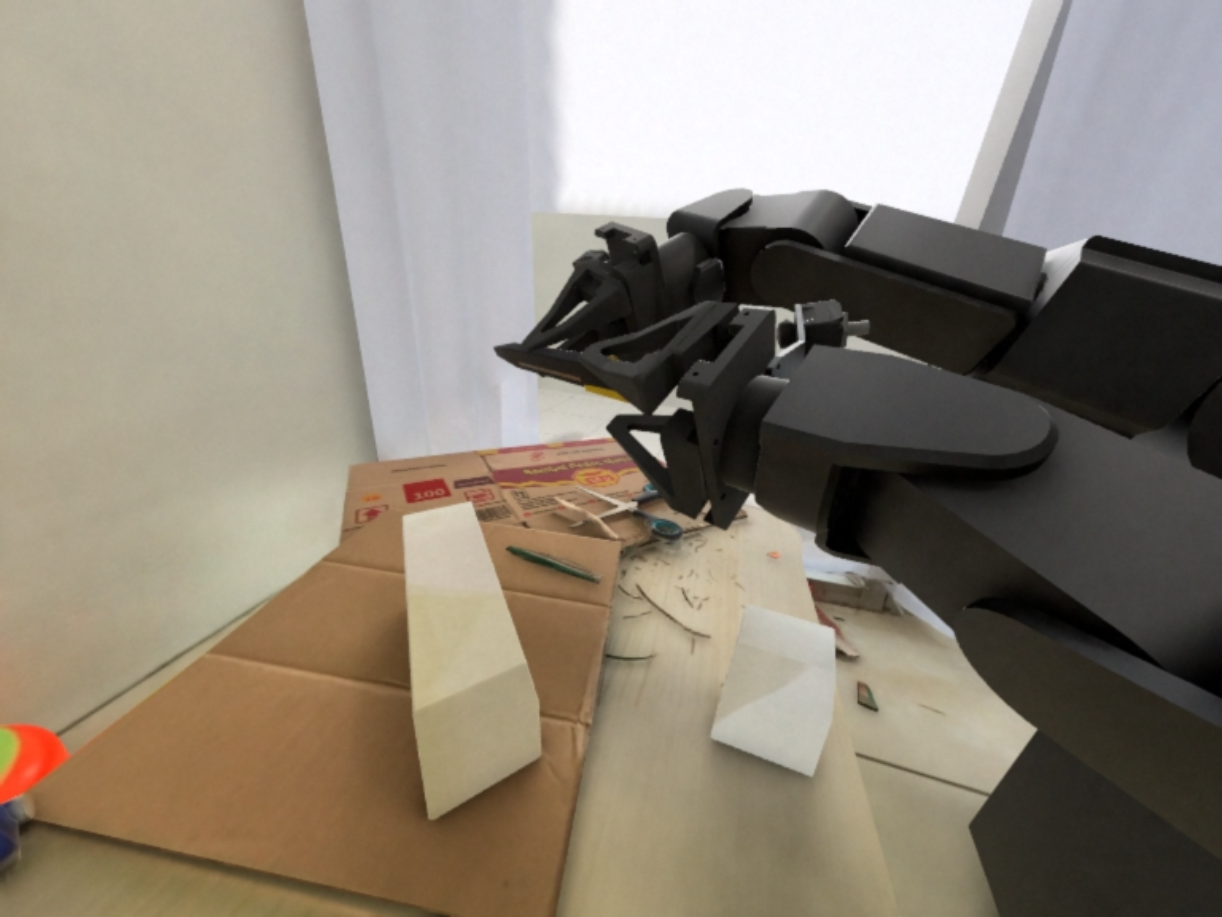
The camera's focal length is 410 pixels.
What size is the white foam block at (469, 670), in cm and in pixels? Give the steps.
Real size: about 16.1 cm
Opposite edges: (444, 506), (487, 787)
Size in pixels = sqrt((487 - 444)^2 + (787 - 506)^2) = 284 px
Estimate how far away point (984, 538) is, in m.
0.116
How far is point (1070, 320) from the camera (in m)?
0.209
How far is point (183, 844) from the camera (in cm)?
17.1
